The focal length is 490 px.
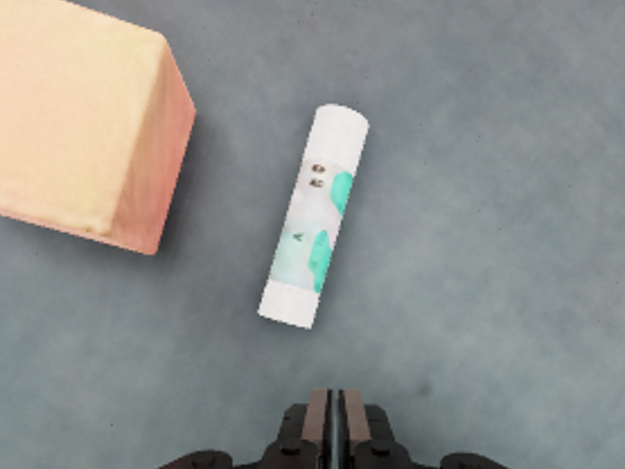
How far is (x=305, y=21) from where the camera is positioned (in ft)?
0.788

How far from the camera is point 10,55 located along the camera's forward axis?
159 millimetres

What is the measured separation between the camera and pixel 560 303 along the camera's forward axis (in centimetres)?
23.3

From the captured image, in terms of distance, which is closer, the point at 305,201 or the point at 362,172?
the point at 305,201

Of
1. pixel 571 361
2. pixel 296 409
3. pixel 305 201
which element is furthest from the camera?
pixel 571 361

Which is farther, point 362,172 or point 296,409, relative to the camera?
point 362,172

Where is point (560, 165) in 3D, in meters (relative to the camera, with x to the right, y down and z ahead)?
(0.123, -0.033, 0.243)

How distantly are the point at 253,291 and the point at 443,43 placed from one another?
0.489 feet

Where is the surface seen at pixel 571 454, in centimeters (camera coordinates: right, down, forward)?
(12.6, 10.7, 22.4)

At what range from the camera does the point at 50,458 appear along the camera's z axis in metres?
0.204

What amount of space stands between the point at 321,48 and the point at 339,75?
0.049ft

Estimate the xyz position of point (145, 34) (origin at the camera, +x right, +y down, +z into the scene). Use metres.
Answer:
(-0.051, -0.061, 0.163)

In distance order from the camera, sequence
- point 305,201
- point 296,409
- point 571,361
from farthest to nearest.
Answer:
point 571,361
point 305,201
point 296,409

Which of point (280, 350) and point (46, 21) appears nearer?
point (46, 21)

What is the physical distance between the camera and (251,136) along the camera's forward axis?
0.231 meters

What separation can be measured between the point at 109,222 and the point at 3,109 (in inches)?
1.77

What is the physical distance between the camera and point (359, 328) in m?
0.223

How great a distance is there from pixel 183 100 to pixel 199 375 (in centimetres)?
11.5

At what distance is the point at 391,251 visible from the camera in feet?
0.752

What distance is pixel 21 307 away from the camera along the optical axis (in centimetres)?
21.2

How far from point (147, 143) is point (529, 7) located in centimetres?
19.8

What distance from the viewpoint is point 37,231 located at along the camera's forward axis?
0.217m

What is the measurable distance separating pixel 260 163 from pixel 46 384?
0.132 meters
